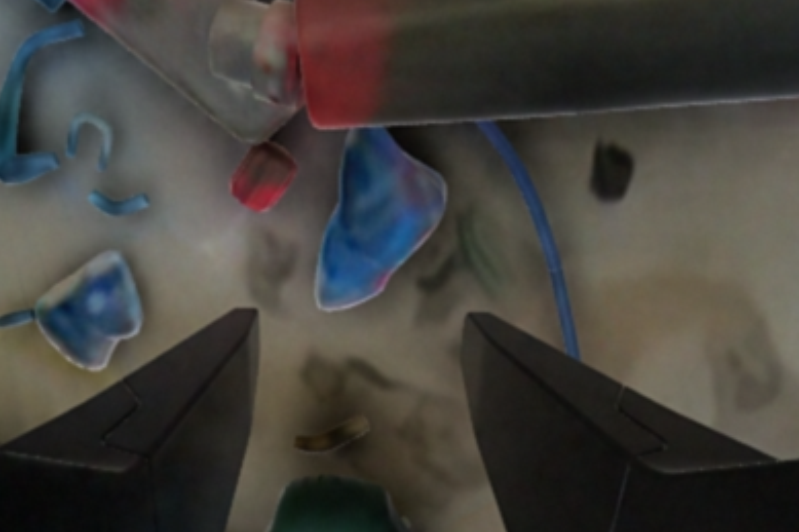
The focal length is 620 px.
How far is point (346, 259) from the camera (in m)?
0.128
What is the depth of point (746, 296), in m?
0.147
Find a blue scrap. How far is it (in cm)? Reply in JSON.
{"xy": [358, 266], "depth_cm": 12.9}
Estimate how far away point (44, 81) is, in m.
0.128
